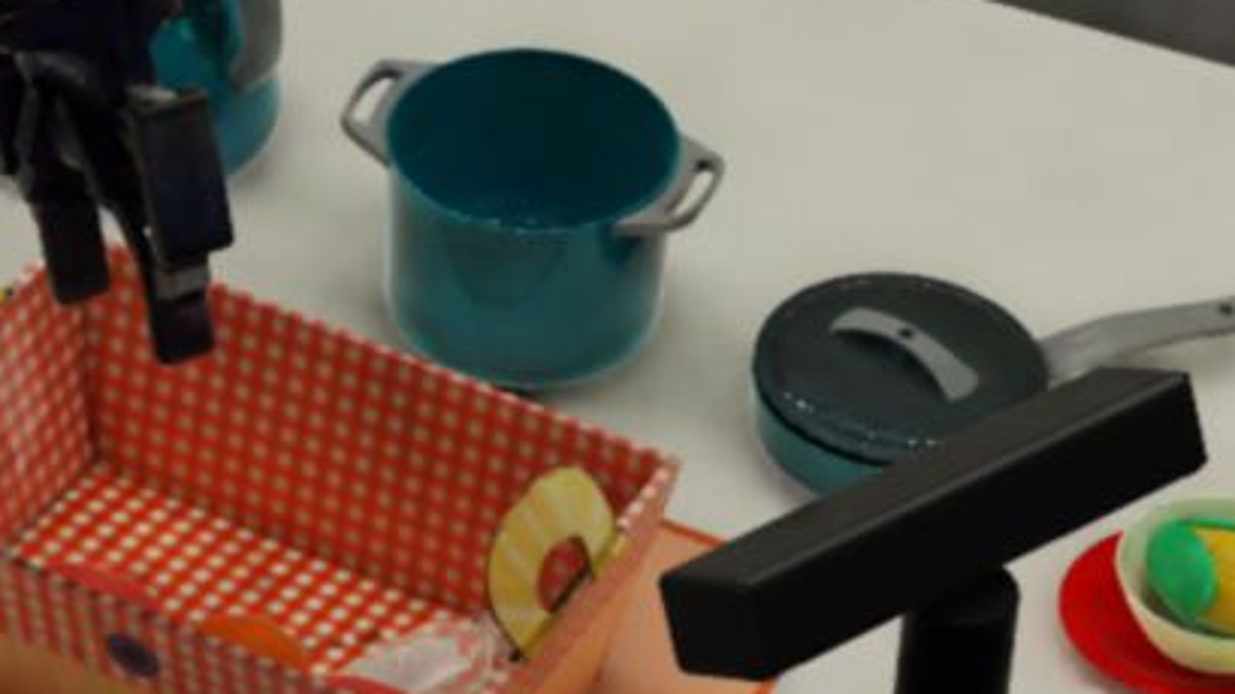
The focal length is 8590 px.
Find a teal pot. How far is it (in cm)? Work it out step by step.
Position in the image: (520, 236)
Opposite edges: (532, 48), (532, 385)
Span in pixels = 385 − 48 = 337 px
Real span ≈ 13.7 cm
Depth = focal length × real span ÷ span in pixels = 8590 × 13.7 ÷ 337 = 349.2 cm
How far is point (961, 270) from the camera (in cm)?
337.7
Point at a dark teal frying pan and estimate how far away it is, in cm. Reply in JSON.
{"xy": [1118, 345], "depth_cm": 331.0}
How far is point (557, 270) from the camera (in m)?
3.255
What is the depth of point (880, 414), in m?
3.244
